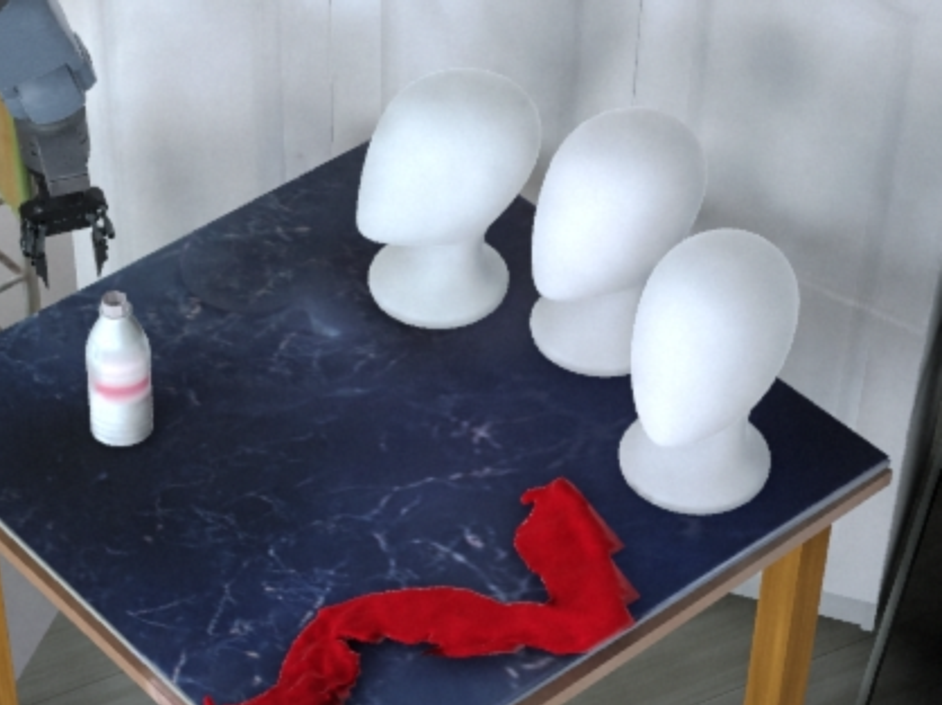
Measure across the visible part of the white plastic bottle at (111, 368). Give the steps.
Physical size ≈ 6.7 cm
Endpoints: (88, 369), (150, 367)
Size in the image = √((150 - 88)² + (369 - 367)²) = 62 px
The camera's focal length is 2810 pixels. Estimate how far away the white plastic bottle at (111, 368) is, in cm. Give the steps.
Depth = focal length · physical size / size in the image = 2810 · 6.7 / 62 = 303.7 cm
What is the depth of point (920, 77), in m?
3.20
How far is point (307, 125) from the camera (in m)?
3.60
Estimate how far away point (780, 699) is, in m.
3.29
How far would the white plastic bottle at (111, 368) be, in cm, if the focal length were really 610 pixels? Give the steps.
Depth = focal length · physical size / size in the image = 610 · 6.7 / 62 = 65.9 cm
